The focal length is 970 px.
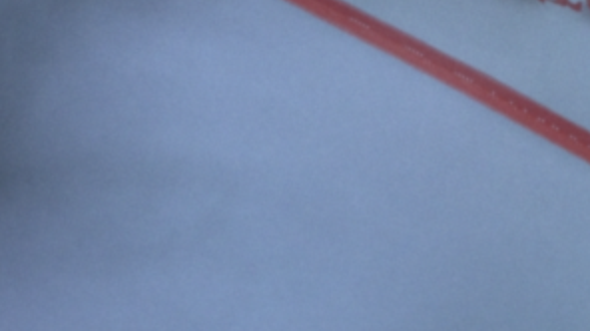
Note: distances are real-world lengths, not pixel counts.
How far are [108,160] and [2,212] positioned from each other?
43 millimetres

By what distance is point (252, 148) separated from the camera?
0.375 metres

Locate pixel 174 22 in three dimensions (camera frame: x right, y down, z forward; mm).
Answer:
(-51, -60, 407)

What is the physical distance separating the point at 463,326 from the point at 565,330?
35 millimetres

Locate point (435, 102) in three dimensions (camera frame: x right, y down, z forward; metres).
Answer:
(0.057, -0.025, 0.390)

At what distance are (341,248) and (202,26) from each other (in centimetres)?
11.7

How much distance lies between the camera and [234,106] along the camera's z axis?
0.385 meters

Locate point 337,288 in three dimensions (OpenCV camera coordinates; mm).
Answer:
(15, 43, 345)

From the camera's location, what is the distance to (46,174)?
1.196ft

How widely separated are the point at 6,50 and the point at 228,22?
92 mm

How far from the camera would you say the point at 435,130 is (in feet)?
1.257

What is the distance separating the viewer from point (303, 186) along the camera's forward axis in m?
0.367

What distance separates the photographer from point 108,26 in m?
0.404

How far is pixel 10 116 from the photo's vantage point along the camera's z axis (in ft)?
1.239

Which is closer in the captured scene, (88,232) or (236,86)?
(88,232)

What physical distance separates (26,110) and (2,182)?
0.109ft

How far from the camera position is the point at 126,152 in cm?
37.1

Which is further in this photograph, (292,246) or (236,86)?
(236,86)

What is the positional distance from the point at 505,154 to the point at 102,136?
15.6cm

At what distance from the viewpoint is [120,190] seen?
36.2 cm
